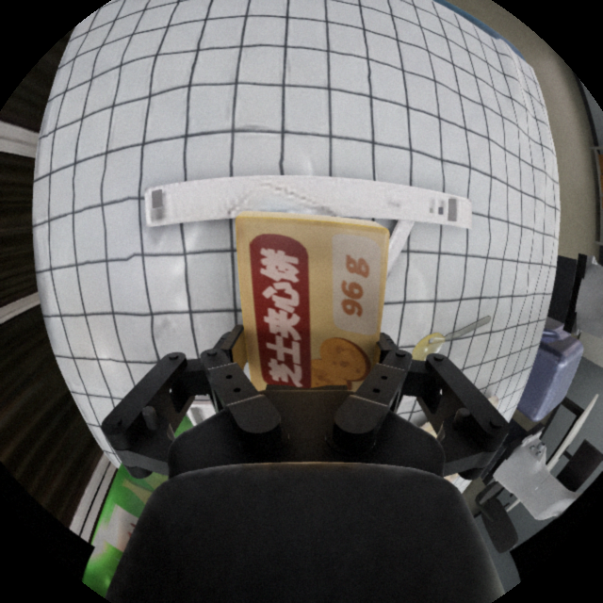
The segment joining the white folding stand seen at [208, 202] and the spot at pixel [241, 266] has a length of 6 cm.
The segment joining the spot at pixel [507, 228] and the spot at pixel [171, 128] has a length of 36 cm.
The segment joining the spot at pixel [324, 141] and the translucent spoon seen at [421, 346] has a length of 21 cm.
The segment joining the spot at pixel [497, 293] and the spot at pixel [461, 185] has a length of 14 cm.
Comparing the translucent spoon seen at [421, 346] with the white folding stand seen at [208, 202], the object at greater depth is the translucent spoon.
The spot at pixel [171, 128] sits 14 cm from the camera.
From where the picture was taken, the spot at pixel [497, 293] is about 24 cm away.
